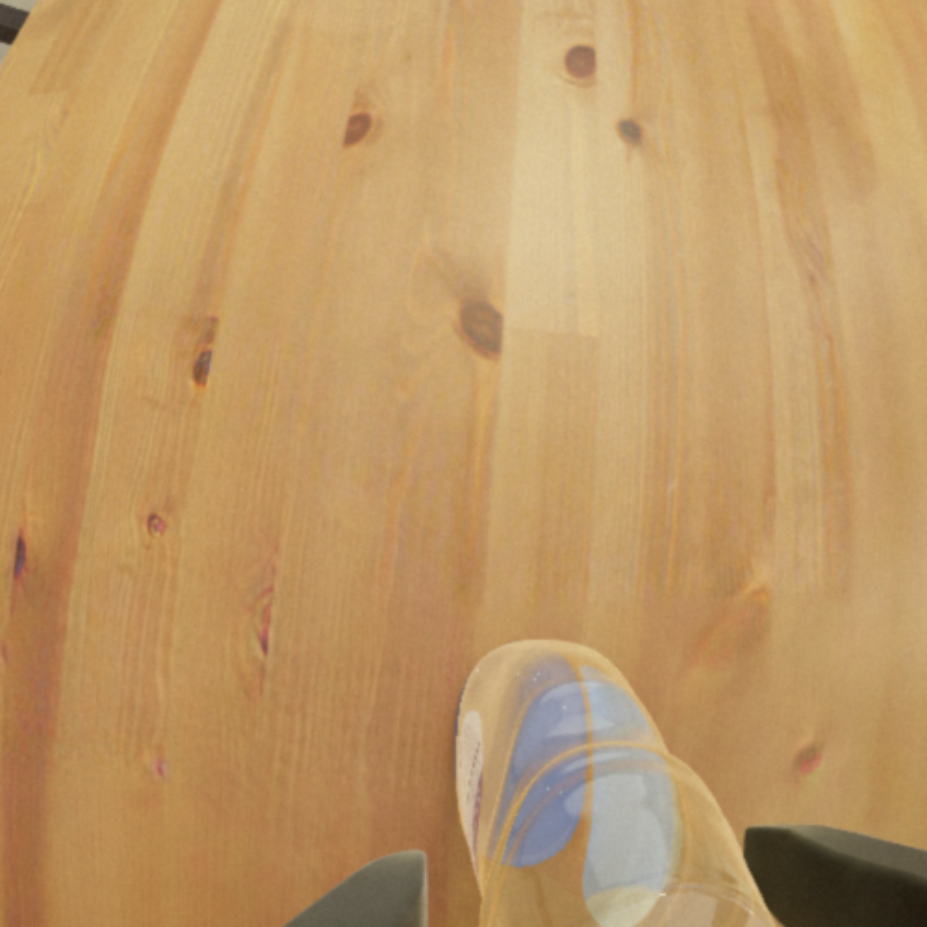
The fingertips would draw level with the point at (481, 223) after a forward move of 7 inches.
Distance from the fingertips to the point at (249, 673): 8 inches.
Judging by the wrist camera, the tool tip reaches alignment with the point at (481, 223) by moving up.
To center on the point at (481, 223), the arm must translate left.
